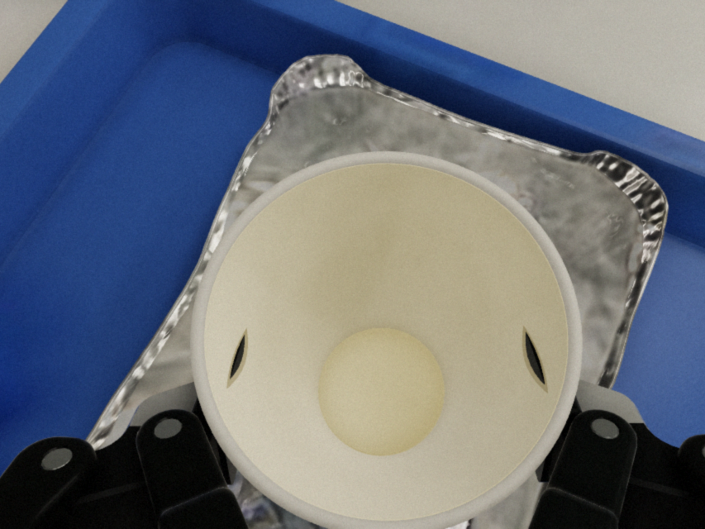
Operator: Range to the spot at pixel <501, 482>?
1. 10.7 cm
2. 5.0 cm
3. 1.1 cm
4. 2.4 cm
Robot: 1. 10.7 cm
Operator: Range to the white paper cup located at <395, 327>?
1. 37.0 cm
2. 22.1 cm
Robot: 2. 22.1 cm
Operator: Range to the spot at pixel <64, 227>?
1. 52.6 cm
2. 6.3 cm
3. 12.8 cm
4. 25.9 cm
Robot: 4. 25.9 cm
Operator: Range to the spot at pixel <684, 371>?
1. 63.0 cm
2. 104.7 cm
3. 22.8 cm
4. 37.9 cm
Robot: 3. 22.8 cm
